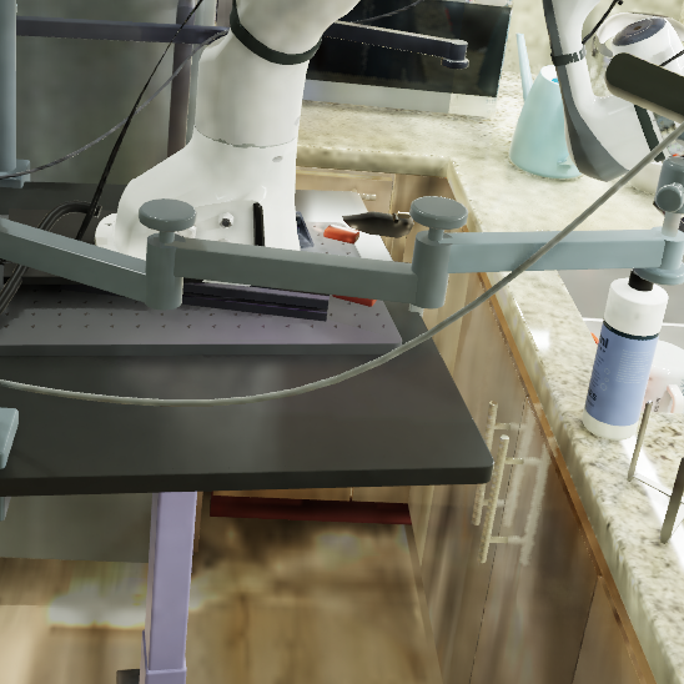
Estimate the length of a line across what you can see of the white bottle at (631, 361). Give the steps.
True span ≈ 6.0 cm
Edges: (595, 353), (651, 366)
Span in the image = √((651 − 595)² + (366 − 353)²) = 57 px
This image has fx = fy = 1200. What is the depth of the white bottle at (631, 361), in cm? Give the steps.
Depth = focal length × true span / span in the image = 1200 × 6.0 / 57 = 126.3 cm
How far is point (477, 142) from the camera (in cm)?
222.9
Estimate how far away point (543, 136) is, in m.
2.07
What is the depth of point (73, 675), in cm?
208.4
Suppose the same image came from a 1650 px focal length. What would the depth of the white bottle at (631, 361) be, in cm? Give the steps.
Depth = focal length × true span / span in the image = 1650 × 6.0 / 57 = 173.7 cm
